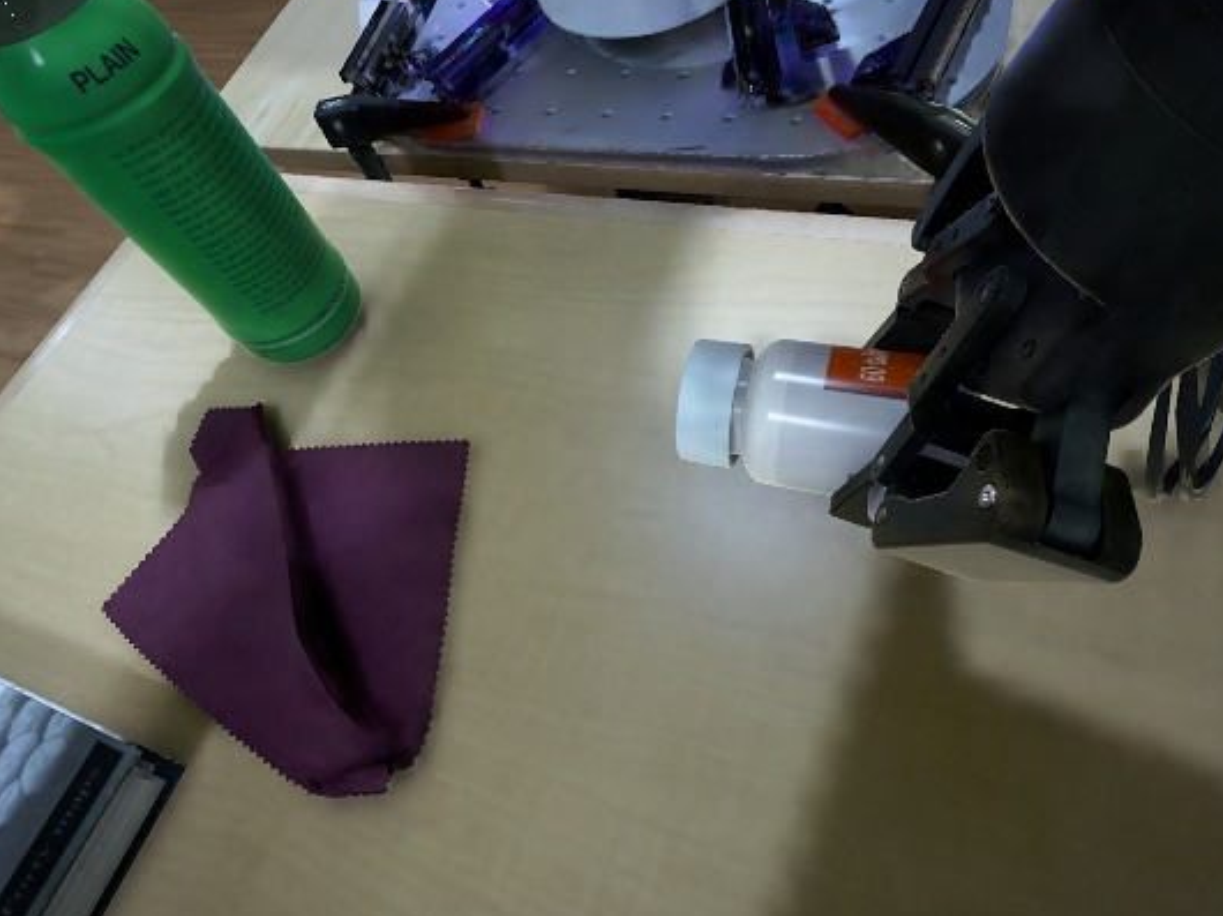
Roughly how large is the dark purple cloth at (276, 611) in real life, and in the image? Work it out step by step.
Physical size ≈ 12.8 cm
Edges: (251, 752), (306, 447)
Size in pixels = √((306 − 251)² + (752 − 447)²) = 310 px
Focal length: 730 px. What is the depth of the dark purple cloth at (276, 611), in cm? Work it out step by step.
Depth = focal length × physical size / size in pixels = 730 × 12.8 / 310 = 30.1 cm
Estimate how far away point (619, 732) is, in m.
0.252
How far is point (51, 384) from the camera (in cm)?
39.6
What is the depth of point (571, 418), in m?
0.323
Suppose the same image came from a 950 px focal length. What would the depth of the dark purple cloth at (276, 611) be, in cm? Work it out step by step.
Depth = focal length × physical size / size in pixels = 950 × 12.8 / 310 = 39.2 cm
